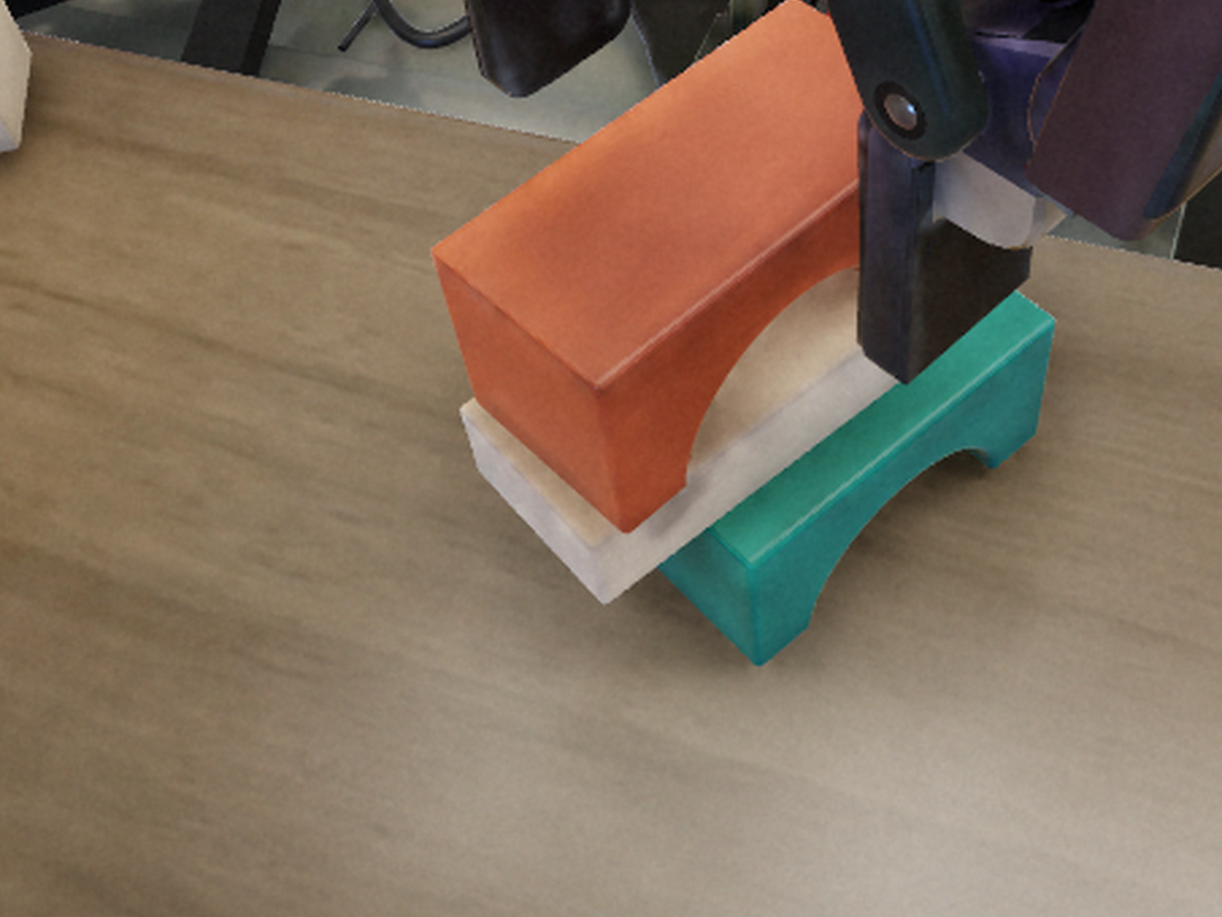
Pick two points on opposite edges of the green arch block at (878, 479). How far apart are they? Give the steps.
Real size ≈ 6.3 cm
Edge pixels: (708, 616), (1051, 342)
Size in pixels = √((1051 - 708)² + (616 - 342)²) = 439 px
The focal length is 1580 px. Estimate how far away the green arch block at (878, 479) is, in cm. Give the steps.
Depth = focal length · real size / size in pixels = 1580 · 6.3 / 439 = 22.7 cm
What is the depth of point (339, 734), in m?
0.23
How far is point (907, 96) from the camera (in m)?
0.13
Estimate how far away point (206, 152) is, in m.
0.30
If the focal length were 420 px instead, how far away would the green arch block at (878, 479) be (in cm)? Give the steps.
Depth = focal length · real size / size in pixels = 420 · 6.3 / 439 = 6.0 cm
